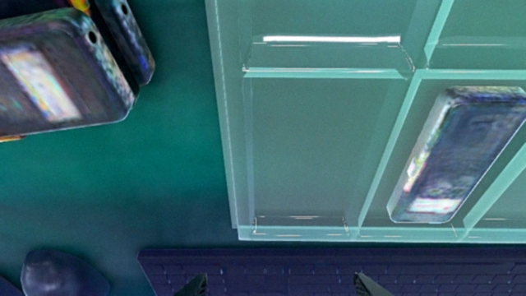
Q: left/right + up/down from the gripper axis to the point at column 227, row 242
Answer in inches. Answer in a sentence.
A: Aligning the claw with the point at column 227, row 242 in the gripper frame takes 1.5 inches left and 4.3 inches down.
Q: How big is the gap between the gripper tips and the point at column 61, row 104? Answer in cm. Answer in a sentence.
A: From the end effector fingertips to the point at column 61, row 104 it is 11.2 centimeters.
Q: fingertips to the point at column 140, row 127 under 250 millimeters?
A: yes
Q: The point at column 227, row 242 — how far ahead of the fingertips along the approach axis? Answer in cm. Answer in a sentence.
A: The axial distance from the jaws to the point at column 227, row 242 is 14.2 centimeters.
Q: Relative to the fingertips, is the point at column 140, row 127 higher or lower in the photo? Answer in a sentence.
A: In the photo, the point at column 140, row 127 appears higher than the fingertips.
